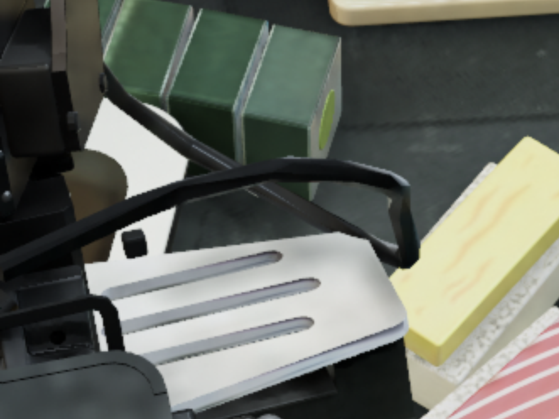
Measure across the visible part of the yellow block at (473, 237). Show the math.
Physical size ≈ 2.7 cm
Endpoints: (449, 215), (520, 280)
Apparent size = √((520 - 449)² + (280 - 215)²) = 96 px
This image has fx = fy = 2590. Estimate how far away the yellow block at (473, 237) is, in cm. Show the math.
Distance from the camera = focal length · physical size / apparent size = 2590 · 2.7 / 96 = 72.8 cm
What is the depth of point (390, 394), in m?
0.516
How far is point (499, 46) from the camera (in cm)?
81.4
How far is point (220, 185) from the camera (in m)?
0.462
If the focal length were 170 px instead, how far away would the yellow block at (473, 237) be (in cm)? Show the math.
Distance from the camera = focal length · physical size / apparent size = 170 · 2.7 / 96 = 4.8 cm
